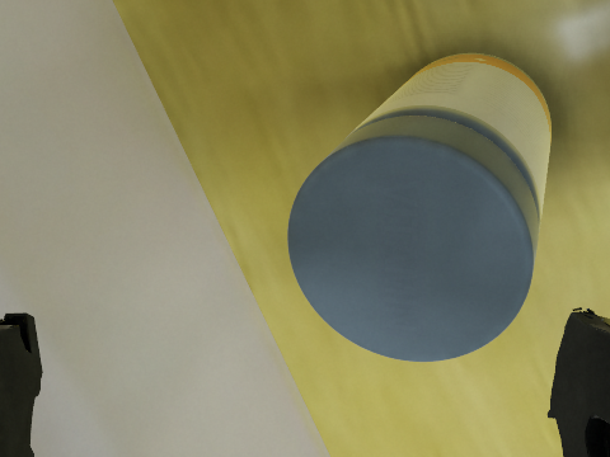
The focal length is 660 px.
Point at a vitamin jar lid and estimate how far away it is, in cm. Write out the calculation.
Pixel: (421, 199)
Edges: (330, 153), (506, 328)
Span in the image = sqrt((506 - 330)^2 + (328 - 153)^2) = 248 px
Actual span: about 4.9 cm
Distance = focal length * actual span / span in the image = 660 * 4.9 / 248 = 13.0 cm
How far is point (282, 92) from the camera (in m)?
0.23
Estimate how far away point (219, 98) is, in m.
0.24
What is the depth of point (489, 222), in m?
0.12
